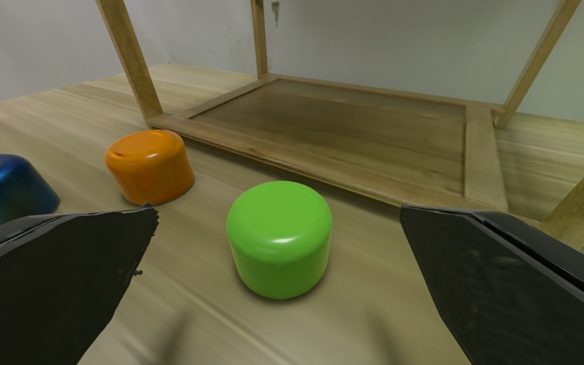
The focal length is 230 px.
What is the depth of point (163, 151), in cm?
15.6
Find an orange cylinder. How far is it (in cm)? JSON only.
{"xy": [139, 189], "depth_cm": 15.8}
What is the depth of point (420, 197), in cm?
14.4
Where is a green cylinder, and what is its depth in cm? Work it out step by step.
Position in the image: (292, 287)
Edges: (237, 271), (326, 264)
Apparent size = √((326 - 237)² + (271 - 264)²) = 89 px
True size ≈ 4.4 cm
Distance from the camera = focal length · true size / apparent size = 230 · 4.4 / 89 = 11.4 cm
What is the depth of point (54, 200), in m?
0.167
